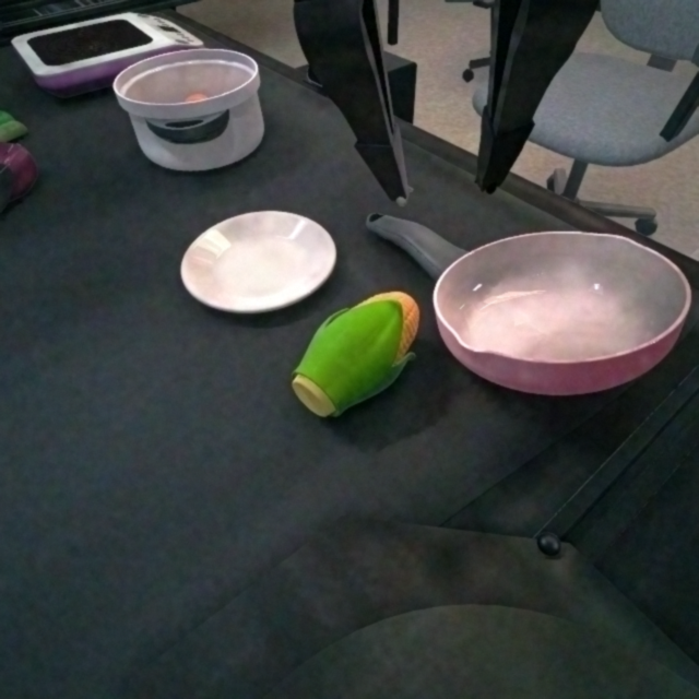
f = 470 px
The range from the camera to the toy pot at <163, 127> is 34.0 cm.
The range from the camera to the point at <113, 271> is 31.3 cm.
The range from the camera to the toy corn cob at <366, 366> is 20.9 cm.
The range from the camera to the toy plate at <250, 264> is 30.7 cm.
